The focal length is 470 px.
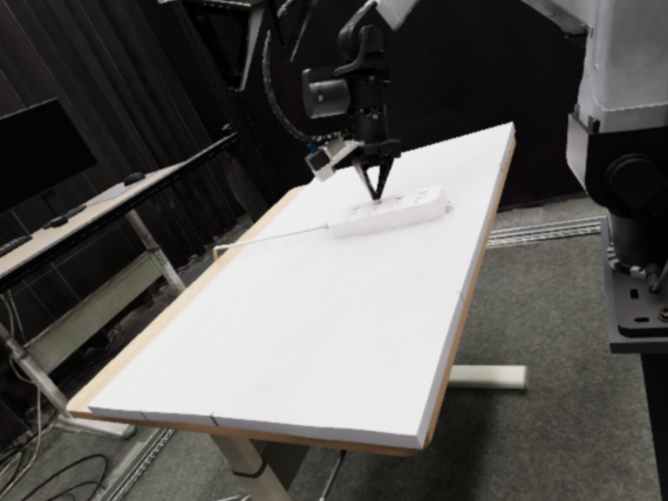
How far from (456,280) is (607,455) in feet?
2.371

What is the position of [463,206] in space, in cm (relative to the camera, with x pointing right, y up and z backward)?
(20.6, 7.0, -75.3)

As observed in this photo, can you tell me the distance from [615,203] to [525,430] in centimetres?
90.4

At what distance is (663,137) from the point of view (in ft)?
1.172

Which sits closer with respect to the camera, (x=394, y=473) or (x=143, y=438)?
(x=394, y=473)

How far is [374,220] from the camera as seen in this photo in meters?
0.787

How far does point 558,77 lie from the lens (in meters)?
1.744

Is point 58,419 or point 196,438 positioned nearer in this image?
point 196,438

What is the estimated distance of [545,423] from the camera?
44.09 inches

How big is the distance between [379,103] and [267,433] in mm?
515

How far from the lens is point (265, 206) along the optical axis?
2.190m

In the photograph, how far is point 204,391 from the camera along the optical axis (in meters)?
0.579

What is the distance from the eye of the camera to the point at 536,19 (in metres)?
1.681

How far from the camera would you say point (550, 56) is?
5.649ft

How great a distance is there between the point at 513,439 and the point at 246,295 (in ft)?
2.509

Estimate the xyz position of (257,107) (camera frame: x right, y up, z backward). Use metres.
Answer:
(-0.386, 0.719, -2.361)

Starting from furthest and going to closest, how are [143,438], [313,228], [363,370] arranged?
[143,438]
[313,228]
[363,370]
